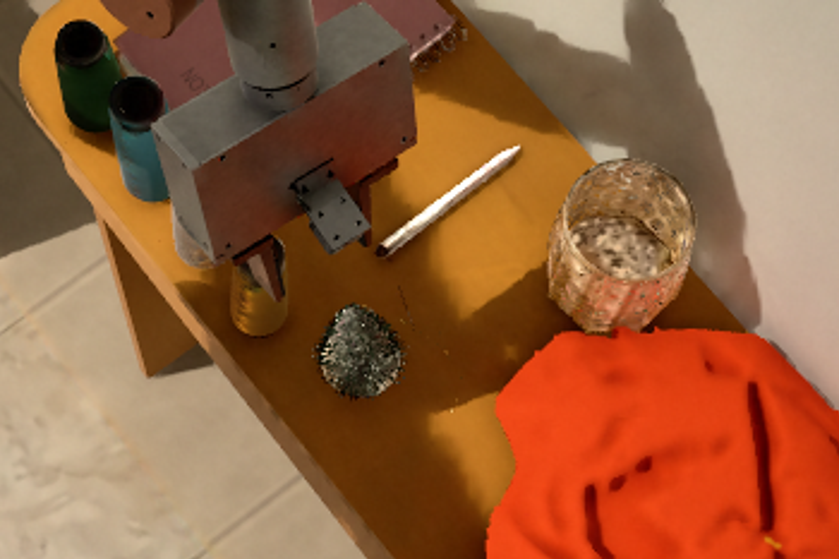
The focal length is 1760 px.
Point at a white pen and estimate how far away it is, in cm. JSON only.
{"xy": [403, 233], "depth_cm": 124.9}
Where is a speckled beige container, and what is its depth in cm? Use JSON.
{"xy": [602, 265], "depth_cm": 125.2}
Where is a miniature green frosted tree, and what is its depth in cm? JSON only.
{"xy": [367, 346], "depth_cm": 112.7}
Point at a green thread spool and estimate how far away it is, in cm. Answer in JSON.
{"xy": [87, 51], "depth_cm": 122.7}
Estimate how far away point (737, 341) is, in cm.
120.5
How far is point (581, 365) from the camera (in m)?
1.187
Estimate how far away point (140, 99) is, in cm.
118.5
